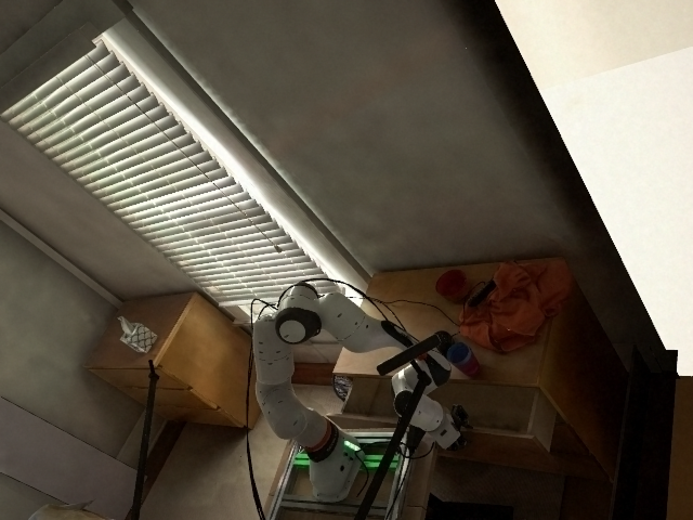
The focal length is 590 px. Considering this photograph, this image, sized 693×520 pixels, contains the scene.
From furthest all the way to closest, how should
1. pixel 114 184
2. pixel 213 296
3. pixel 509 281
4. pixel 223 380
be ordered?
pixel 223 380, pixel 213 296, pixel 114 184, pixel 509 281

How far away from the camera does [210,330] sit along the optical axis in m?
3.381

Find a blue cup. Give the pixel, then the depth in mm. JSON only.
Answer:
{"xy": [455, 358], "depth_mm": 1881}

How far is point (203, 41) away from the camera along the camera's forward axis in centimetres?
180.9

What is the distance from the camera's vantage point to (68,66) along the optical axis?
1.959m

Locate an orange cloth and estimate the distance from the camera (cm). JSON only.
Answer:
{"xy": [522, 315], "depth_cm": 184.3}

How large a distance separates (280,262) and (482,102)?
4.128 ft

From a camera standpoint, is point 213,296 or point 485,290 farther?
point 213,296

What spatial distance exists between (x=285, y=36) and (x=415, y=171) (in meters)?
0.587

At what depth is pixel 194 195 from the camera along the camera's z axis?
239.0 cm

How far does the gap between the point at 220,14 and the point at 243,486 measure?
2.520 m

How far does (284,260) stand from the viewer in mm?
2573

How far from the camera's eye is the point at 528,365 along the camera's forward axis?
70.18 inches

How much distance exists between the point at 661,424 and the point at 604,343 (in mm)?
368

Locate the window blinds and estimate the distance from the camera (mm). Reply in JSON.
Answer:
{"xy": [62, 61], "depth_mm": 1947}

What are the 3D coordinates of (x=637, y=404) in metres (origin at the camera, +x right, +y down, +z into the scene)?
(1.086, 0.540, 2.207)

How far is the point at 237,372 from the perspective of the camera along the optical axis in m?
3.492

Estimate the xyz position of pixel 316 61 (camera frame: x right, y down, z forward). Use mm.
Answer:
(-86, -575, 1710)

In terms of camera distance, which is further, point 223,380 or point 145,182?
point 223,380

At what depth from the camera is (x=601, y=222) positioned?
181.8 cm
